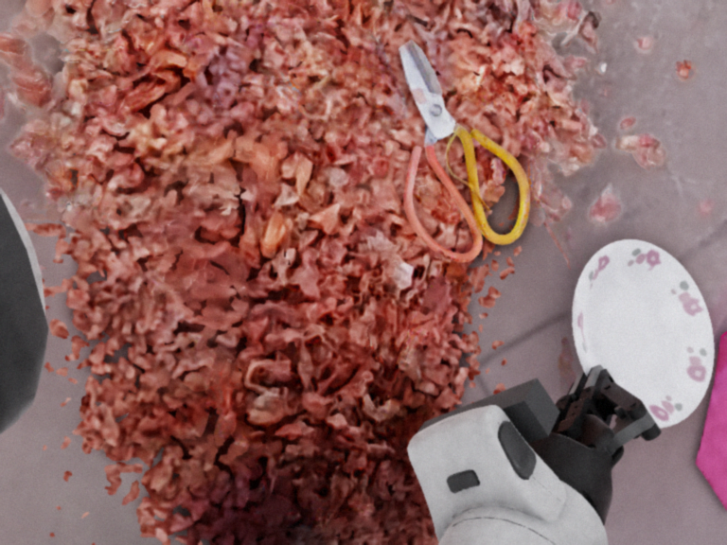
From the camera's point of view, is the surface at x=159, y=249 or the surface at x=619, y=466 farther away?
the surface at x=619, y=466
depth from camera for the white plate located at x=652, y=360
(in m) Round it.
~0.65 metres
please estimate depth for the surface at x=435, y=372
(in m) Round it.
~0.63 metres
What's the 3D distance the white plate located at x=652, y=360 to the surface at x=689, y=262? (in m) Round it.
~0.11 metres
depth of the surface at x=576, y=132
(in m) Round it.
~0.67 metres
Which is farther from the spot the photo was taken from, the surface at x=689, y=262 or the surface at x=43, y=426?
the surface at x=689, y=262
